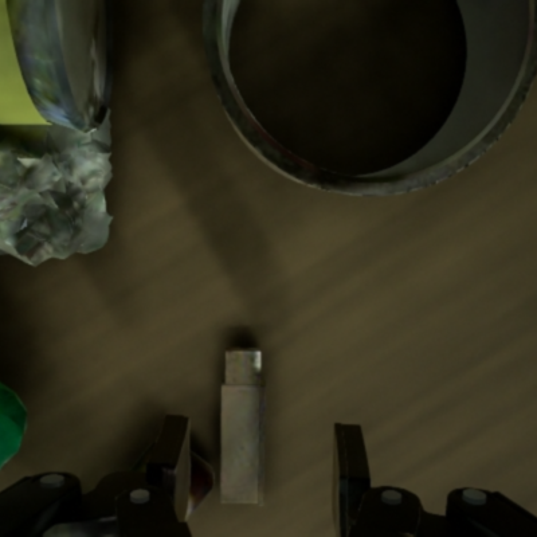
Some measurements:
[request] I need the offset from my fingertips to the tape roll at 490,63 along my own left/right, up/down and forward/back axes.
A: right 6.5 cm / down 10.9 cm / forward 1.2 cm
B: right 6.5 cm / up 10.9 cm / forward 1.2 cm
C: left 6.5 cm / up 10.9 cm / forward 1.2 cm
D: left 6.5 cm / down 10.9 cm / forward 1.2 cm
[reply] B
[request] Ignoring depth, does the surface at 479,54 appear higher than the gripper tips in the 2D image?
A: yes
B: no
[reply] A
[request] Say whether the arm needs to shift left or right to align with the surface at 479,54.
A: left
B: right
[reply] B
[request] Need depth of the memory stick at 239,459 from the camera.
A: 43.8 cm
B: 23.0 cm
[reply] B
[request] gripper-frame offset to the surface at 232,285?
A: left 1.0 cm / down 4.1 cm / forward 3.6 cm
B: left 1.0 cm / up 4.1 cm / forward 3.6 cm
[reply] B
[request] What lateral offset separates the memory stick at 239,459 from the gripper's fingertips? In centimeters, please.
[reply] left 0.7 cm
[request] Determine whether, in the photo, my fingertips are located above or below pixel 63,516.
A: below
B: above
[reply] B
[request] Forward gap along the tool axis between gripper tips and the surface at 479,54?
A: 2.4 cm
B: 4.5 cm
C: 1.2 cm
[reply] A
